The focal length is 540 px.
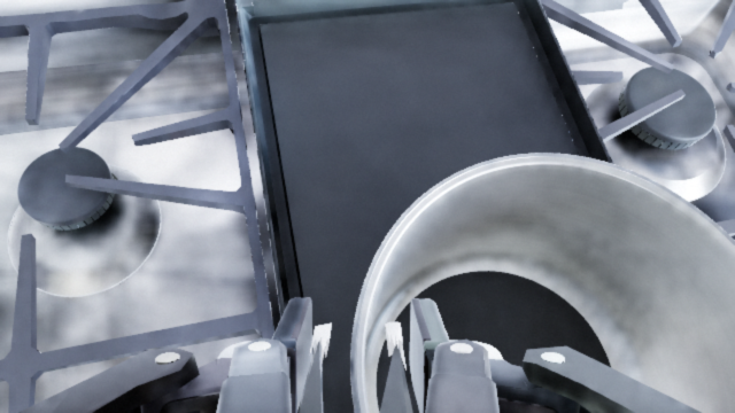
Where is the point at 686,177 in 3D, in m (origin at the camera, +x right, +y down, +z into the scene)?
(0.268, -0.025, 0.452)

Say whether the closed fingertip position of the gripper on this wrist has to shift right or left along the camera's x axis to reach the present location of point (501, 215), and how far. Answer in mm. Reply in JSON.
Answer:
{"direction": "right", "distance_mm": 67}

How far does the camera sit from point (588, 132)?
35.1cm

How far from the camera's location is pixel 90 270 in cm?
37.4

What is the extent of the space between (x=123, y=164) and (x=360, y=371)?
0.319m

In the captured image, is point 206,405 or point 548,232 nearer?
point 206,405

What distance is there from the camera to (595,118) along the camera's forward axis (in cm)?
47.5

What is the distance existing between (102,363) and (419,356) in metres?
0.298

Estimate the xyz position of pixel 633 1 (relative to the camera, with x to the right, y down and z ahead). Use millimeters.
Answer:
(251, -193, 508)

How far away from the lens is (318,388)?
0.070 meters

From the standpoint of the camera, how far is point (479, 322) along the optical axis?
0.967 feet

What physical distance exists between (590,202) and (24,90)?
42.2 centimetres

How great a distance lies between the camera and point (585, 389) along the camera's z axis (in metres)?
0.101

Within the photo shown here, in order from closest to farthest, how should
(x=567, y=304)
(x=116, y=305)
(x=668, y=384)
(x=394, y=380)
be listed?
(x=394, y=380) < (x=668, y=384) < (x=567, y=304) < (x=116, y=305)

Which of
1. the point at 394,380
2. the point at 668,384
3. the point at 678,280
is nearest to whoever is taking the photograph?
the point at 394,380

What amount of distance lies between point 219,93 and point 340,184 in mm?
192

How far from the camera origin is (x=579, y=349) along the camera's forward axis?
29.4cm

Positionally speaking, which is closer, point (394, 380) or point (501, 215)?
point (394, 380)

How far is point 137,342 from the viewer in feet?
0.969

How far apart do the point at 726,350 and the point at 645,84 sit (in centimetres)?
29.6

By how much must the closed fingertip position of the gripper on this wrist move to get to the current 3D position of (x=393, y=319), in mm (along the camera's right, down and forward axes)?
(15, 23, 126)

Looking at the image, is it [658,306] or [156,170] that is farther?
[156,170]

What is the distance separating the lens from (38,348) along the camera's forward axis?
1.176 feet

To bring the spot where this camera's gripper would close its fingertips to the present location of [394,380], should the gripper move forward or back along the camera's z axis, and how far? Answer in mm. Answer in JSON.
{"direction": "back", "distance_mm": 92}

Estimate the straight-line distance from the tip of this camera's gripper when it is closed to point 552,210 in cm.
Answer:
13.5

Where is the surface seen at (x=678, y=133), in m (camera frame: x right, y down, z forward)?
(0.254, -0.060, 0.440)

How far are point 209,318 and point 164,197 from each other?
94 millimetres
